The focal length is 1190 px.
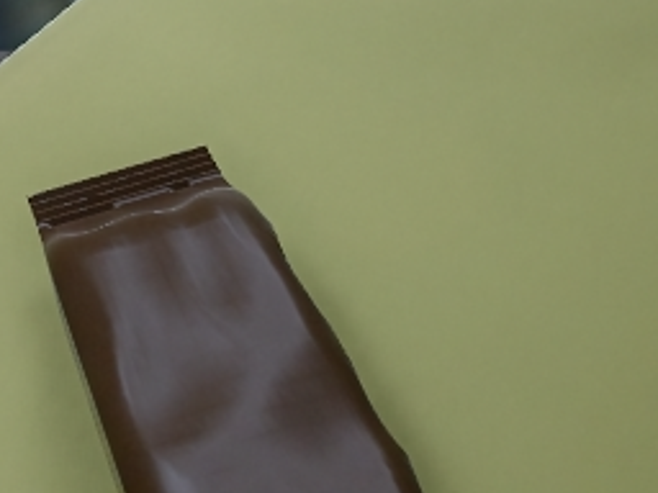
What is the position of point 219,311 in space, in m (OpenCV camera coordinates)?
(-0.019, 0.011, 0.205)

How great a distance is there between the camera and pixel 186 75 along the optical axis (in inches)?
12.08

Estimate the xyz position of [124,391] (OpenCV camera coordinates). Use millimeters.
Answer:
(-33, 24, 194)

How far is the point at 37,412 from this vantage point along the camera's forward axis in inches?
9.00

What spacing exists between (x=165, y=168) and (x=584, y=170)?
90mm

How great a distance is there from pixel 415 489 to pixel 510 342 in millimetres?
63

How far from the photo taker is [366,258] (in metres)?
0.26

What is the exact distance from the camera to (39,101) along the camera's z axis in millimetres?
302

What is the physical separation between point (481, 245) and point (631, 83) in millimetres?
65

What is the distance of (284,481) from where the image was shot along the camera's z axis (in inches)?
7.12

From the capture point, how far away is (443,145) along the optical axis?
28.3 centimetres

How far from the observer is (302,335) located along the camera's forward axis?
7.93 inches

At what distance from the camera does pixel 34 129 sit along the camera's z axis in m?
0.29
